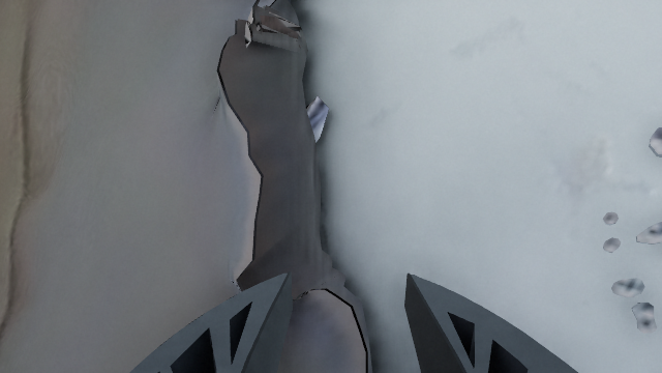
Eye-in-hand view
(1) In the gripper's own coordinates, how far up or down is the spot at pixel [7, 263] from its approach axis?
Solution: Down 1.0 in
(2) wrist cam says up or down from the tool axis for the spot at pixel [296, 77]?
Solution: Up
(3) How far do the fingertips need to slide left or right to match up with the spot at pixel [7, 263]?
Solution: Left 5.2 in
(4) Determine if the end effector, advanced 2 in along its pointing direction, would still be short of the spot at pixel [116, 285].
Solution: No
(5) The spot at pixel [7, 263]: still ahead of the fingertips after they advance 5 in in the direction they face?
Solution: No
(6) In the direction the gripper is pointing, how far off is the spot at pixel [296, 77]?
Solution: 2.6 in
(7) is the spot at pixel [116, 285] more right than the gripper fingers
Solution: No
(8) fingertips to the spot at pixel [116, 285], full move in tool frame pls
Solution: Left 2.8 in; down 0.4 in; forward 1.0 in
